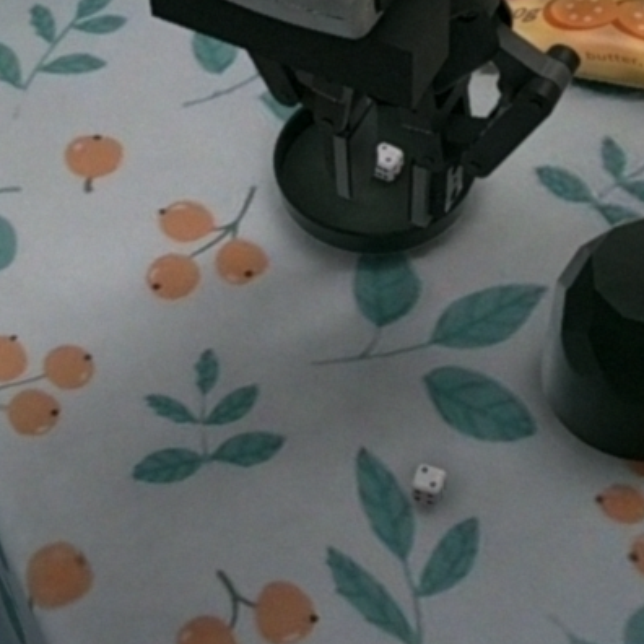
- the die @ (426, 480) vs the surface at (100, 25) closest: The die @ (426, 480)
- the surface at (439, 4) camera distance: 57cm
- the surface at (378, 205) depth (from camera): 80cm
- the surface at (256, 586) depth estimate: 70cm
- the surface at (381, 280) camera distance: 78cm
